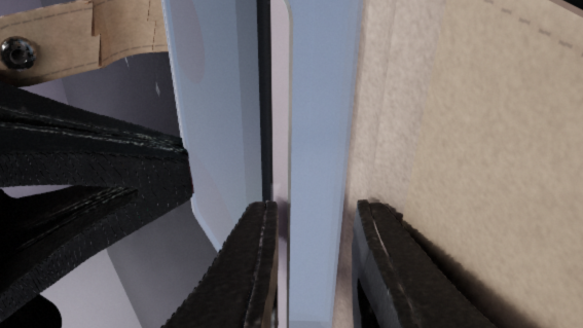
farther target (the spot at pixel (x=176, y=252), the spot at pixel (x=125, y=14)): the spot at pixel (x=176, y=252)
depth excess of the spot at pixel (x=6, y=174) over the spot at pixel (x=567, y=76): 7 cm
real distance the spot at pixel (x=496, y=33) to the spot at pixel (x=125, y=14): 13 cm
